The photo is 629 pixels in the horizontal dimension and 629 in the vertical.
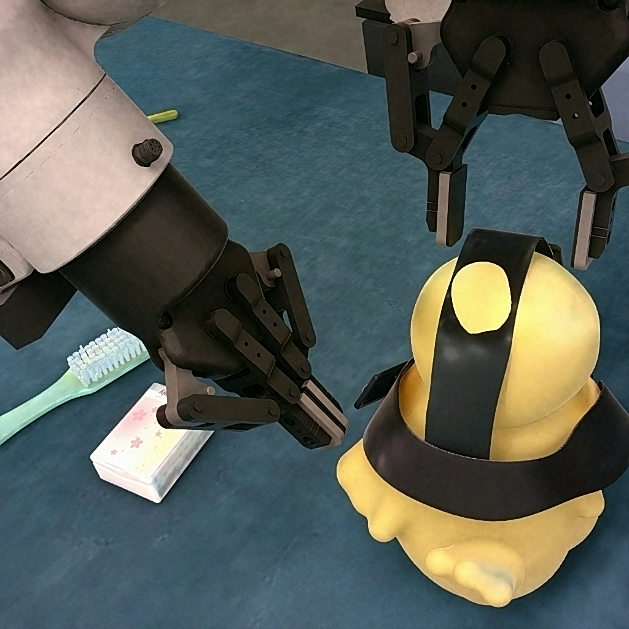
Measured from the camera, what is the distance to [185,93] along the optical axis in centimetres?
100.7

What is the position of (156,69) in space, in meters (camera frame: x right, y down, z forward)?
(-0.174, -0.271, 1.056)

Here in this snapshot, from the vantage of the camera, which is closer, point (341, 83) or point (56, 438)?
point (56, 438)

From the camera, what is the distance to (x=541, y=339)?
0.424 metres

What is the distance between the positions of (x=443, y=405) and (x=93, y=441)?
1.041 feet

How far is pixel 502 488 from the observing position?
445 millimetres

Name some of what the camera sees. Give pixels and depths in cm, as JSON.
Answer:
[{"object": "light green brush", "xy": [110, 352], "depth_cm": 70.6}, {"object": "black head strap", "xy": [485, 493], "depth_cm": 44.6}]

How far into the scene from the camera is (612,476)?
1.565 feet

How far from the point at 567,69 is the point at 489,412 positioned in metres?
0.152

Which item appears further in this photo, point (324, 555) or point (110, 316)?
point (324, 555)

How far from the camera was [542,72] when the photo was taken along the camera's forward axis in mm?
414

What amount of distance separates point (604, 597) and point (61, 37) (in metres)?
0.404

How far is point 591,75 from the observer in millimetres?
405

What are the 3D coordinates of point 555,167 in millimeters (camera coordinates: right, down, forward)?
(206, -126, 817)

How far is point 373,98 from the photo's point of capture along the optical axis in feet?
3.093

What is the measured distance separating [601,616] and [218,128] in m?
0.605

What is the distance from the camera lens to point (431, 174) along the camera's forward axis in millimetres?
459

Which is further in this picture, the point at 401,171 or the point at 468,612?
the point at 401,171
